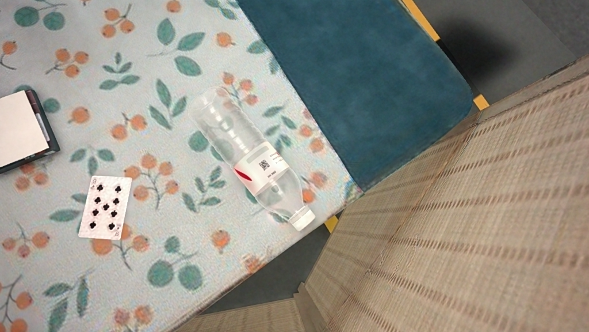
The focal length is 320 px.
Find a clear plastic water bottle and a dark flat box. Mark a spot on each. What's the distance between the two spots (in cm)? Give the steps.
Clear plastic water bottle: pixel (264, 163), depth ≈ 41.3 cm
Dark flat box: pixel (46, 125), depth ≈ 45.2 cm
Gap in the image plane ≈ 31.3 cm
Depth gap = 45.2 − 41.3 = 3.9 cm
Distance = √(gap in the image plane² + depth gap²) = √(31.3² + 3.9²) = 31.5 cm
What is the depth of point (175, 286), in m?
0.434
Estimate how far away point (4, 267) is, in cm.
42.3
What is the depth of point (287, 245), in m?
0.459
